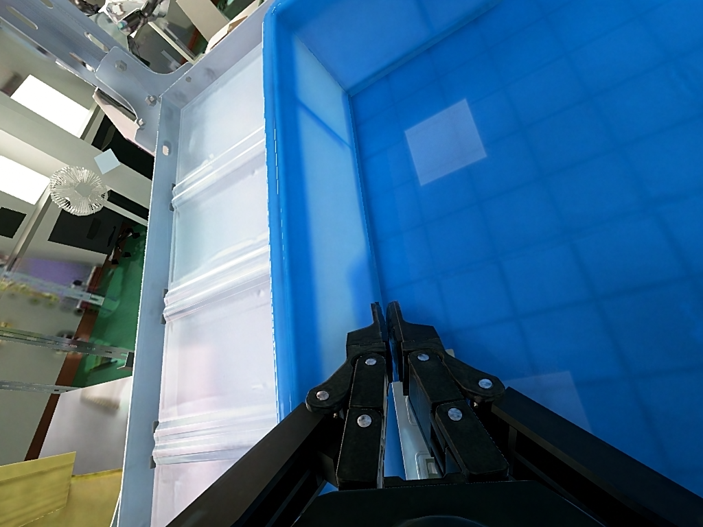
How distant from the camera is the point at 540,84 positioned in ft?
0.594

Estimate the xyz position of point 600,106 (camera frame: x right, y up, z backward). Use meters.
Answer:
(0.117, 0.074, -0.162)

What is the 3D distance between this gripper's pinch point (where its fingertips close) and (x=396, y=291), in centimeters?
2.8

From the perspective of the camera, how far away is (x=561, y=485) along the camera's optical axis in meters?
0.081

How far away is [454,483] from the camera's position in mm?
73

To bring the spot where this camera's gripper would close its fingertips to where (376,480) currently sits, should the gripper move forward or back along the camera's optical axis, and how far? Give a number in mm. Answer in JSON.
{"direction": "back", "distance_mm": 91}

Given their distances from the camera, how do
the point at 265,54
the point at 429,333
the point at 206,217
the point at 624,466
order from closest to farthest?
the point at 624,466
the point at 429,333
the point at 265,54
the point at 206,217

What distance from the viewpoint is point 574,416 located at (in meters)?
0.136

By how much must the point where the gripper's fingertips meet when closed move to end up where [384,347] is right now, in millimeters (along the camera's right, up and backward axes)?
(-4, -5, 44)

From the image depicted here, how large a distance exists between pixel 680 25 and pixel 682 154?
6.4 centimetres

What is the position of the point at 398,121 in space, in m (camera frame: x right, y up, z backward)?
(0.031, 0.094, -0.226)

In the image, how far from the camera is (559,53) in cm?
18.0

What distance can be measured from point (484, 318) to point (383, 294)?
2.22 inches

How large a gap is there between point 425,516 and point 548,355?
111 mm

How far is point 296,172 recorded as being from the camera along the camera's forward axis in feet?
0.559

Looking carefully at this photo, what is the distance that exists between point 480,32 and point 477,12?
0.016 meters

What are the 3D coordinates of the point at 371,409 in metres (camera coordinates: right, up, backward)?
(0.006, -0.041, -0.097)

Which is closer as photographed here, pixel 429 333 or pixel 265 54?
pixel 429 333

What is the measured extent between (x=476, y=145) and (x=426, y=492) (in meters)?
0.175

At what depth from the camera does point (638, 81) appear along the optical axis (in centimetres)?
15.7

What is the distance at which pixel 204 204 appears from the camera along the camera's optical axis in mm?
333

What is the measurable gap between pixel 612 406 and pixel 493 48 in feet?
0.641

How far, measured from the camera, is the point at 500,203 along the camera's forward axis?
175mm

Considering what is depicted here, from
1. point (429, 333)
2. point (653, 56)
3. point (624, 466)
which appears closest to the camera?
point (624, 466)

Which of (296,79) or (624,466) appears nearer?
(624,466)

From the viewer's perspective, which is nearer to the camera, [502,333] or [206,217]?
[502,333]

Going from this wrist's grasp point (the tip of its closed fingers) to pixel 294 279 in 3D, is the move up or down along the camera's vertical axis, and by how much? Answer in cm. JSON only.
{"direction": "up", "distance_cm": 1.8}
